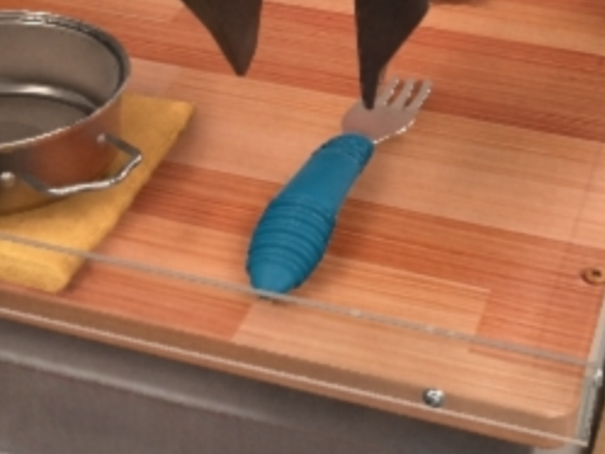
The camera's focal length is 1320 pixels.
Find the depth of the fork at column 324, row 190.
The fork at column 324, row 190 is at a depth of 44.0 centimetres.
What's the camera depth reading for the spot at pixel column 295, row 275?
The range from the camera to the spot at pixel column 295, row 275 is 42.1 centimetres.
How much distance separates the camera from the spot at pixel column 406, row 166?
Seen from the camera, the spot at pixel column 406, row 166 lies at a depth of 48.3 centimetres.
